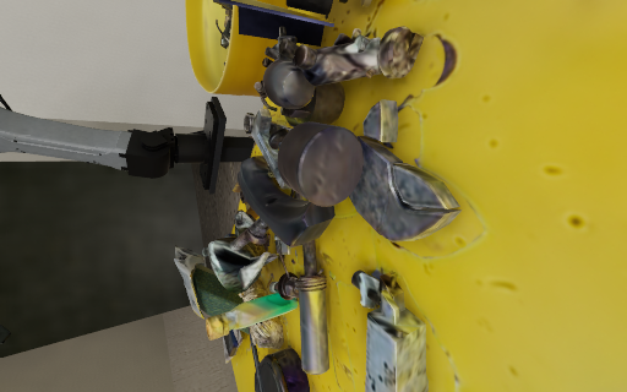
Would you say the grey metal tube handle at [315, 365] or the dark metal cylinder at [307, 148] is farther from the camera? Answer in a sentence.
Of the pair the grey metal tube handle at [315, 365] and the dark metal cylinder at [307, 148], the one farther out is the grey metal tube handle.

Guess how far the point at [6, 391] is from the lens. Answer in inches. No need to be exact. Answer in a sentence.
The distance from the camera to the point at [6, 391] is 38 inches.

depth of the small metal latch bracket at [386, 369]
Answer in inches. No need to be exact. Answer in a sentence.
The distance between the camera and the small metal latch bracket at [386, 369] comes out to 6 inches.

